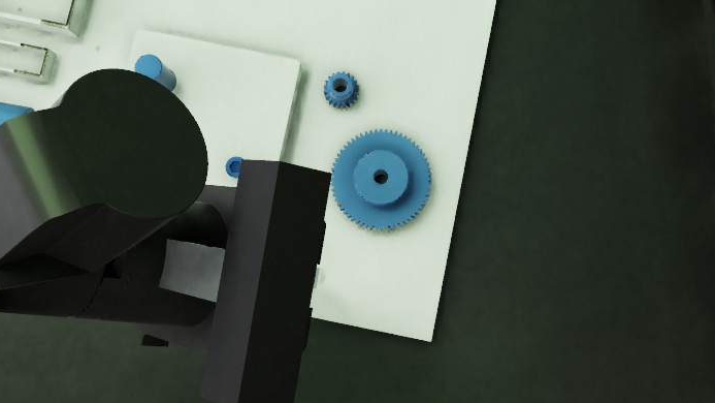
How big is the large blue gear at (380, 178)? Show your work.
Actual span ≈ 6.0 cm
Endpoints: (334, 198), (425, 161)
Span in the image = sqrt((425 - 334)^2 + (198 - 161)^2) = 98 px
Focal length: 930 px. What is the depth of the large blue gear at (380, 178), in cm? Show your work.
Depth = focal length * actual span / span in the image = 930 * 6.0 / 98 = 56.9 cm
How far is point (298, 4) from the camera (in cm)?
59.6
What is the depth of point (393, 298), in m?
0.568
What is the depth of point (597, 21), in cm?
60.1
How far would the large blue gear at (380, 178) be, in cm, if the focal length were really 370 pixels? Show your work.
Depth = focal length * actual span / span in the image = 370 * 6.0 / 98 = 22.7 cm
